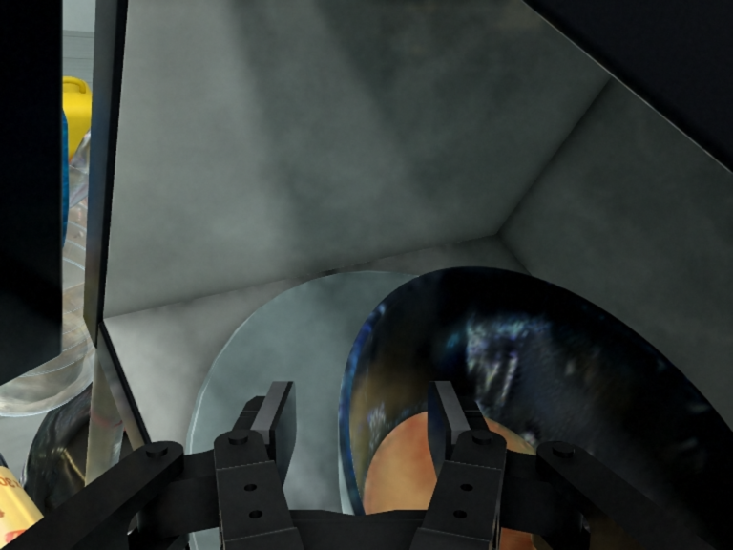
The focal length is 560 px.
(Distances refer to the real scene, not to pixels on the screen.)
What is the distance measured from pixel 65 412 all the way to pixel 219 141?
117.2 cm

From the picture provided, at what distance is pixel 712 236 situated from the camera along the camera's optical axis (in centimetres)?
29.9

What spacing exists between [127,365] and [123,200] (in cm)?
7.5

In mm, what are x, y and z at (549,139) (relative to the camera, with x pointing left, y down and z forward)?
(-112, -83, 344)

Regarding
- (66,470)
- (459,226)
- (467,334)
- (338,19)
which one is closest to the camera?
(338,19)

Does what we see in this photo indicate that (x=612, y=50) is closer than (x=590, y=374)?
Yes

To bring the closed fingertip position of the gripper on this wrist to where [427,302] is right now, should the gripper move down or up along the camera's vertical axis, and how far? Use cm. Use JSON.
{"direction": "up", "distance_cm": 3.4}

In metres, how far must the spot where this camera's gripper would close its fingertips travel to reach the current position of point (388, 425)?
0.062

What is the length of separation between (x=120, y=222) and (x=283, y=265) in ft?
0.318

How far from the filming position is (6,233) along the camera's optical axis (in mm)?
185

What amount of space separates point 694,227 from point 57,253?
0.310m

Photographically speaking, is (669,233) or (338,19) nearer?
(338,19)

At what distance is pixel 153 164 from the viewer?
199mm

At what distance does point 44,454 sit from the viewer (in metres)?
1.092

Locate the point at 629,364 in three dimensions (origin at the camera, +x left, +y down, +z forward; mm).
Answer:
(-115, 39, 245)

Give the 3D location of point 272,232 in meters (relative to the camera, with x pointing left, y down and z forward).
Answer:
(0.045, -0.020, 0.266)

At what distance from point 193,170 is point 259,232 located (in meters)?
0.056

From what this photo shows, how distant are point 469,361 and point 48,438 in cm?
112.1

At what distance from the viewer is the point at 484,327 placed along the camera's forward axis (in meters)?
0.249

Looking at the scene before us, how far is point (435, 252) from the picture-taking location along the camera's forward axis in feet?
1.217

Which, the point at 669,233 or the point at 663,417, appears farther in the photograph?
the point at 669,233

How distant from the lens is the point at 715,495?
21.8 cm

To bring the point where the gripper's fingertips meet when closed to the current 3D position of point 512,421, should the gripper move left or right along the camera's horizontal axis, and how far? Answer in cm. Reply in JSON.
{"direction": "right", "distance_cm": 7.1}

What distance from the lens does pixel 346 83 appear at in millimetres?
219

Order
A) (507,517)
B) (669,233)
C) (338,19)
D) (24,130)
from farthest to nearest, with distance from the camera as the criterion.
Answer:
(669,233), (338,19), (24,130), (507,517)

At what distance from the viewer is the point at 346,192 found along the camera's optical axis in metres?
0.274

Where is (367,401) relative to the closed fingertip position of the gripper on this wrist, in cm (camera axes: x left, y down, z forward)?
(-0.2, 0.2, 2.9)
